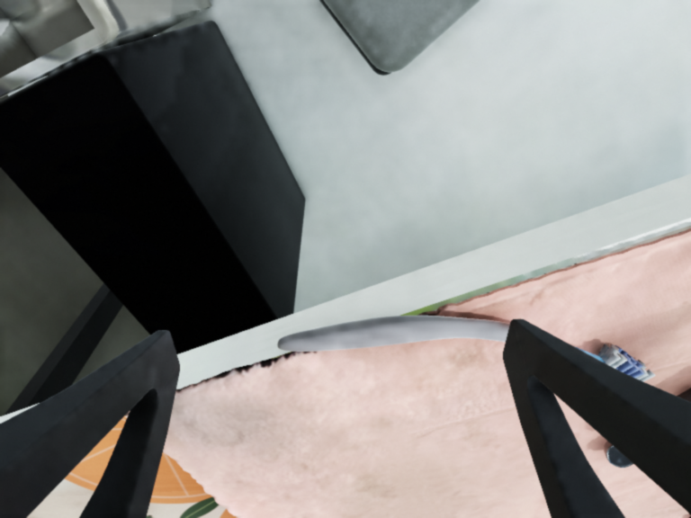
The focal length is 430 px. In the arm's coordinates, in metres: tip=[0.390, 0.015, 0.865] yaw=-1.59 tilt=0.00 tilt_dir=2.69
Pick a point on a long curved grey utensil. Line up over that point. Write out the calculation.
Long curved grey utensil: pixel (383, 335)
Going straight down, the gripper lands at: (329, 38)
Gap right in the picture ≈ 0.020 m
Gap up in the picture ≈ -0.055 m
Picture right, in the arm's axes = (cos(yaw), sin(yaw)) = (cos(-1.59), sin(-1.59)) = (-0.019, -1.000)
Picture up, in the arm's axes = (-sin(yaw), cos(yaw)) = (1.000, -0.019)
Move = gap right · picture right + gap up · picture up = 0.020 · (-0.019, -1.000) + (-0.055) · (1.000, -0.019) = (-0.055, -0.019) m
Target = tip + move = (0.390, 0.015) + (-0.055, -0.019) = (0.335, -0.004) m
Distance to move = √((-0.055)² + (-0.019)²) = 0.058 m
Lined up before the move (within 0.02 m)? 0.058 ≥ 0.02, so no
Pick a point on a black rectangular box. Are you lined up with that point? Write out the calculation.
Black rectangular box: pixel (172, 125)
Going straight down, the gripper lands at: (329, 38)
Gap right in the picture ≈ -0.177 m
Gap up in the picture ≈ -0.045 m
Picture right, in the arm's axes = (cos(yaw), sin(yaw)) = (cos(-1.59), sin(-1.59)) = (-0.019, -1.000)
Picture up, in the arm's axes = (-sin(yaw), cos(yaw)) = (1.000, -0.019)
Move = gap right · picture right + gap up · picture up = -0.177 · (-0.019, -1.000) + (-0.045) · (1.000, -0.019) = (-0.042, 0.178) m
Target = tip + move = (0.390, 0.015) + (-0.042, 0.178) = (0.348, 0.193) m
Distance to move = √((-0.042)² + 0.178²) = 0.183 m
Lined up (within 0.02 m)? 0.183 ≥ 0.02, so no
